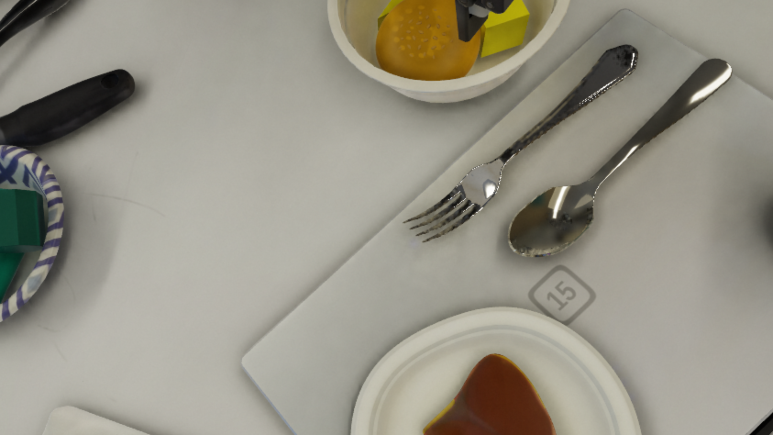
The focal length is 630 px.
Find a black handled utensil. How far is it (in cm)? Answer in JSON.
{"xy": [93, 94], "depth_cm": 50.3}
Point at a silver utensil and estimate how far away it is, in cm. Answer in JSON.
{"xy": [552, 215], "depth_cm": 38.3}
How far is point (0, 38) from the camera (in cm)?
54.6
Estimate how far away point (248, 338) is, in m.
0.432
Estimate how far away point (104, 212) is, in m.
0.493
